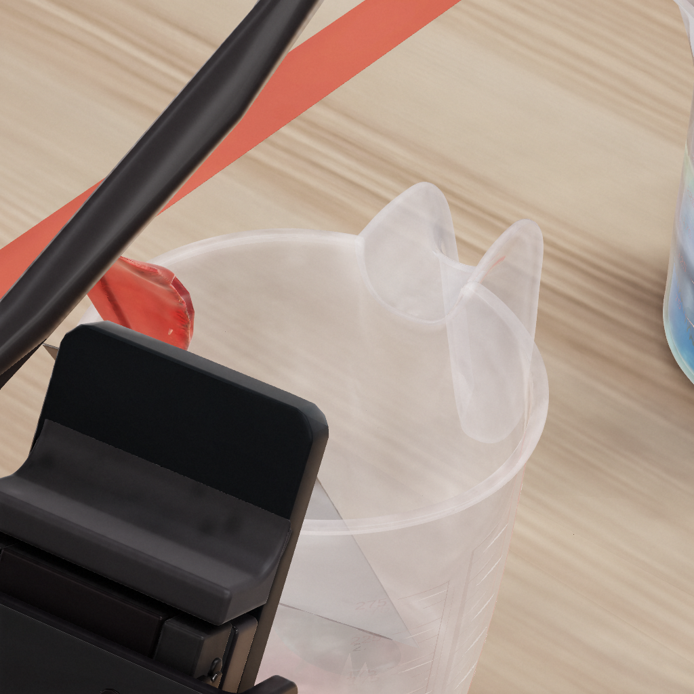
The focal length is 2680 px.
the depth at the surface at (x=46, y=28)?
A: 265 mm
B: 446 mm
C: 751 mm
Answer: C
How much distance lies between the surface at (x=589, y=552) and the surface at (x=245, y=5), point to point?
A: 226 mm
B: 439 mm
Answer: A
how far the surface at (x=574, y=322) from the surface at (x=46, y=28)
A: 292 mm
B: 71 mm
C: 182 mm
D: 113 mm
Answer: C
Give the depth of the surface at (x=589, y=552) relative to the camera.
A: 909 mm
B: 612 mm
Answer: B
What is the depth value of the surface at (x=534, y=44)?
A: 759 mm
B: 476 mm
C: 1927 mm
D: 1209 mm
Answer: A
